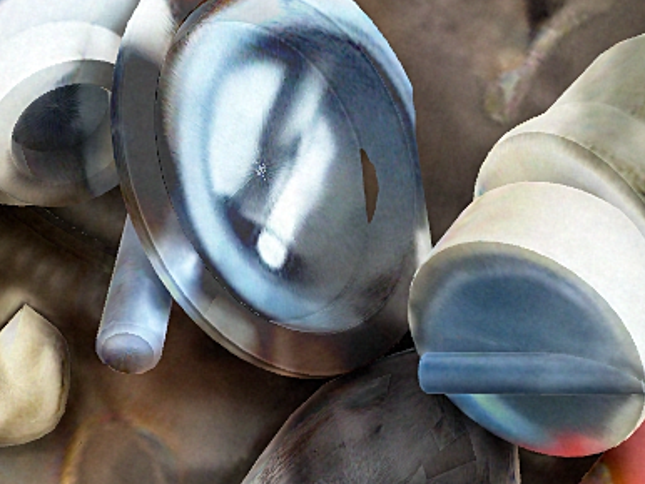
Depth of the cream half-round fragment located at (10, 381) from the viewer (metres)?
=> approx. 0.518 m
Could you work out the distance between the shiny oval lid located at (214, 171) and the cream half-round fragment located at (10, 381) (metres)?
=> approx. 0.080 m
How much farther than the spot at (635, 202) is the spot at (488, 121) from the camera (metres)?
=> approx. 0.092 m
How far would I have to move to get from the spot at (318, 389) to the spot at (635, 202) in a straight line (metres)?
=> approx. 0.116 m
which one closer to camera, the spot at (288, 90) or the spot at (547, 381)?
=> the spot at (547, 381)
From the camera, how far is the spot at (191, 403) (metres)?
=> approx. 0.516 m
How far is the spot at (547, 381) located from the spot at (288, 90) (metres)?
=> approx. 0.124 m
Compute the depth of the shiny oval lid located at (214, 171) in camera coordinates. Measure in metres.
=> approx. 0.510 m
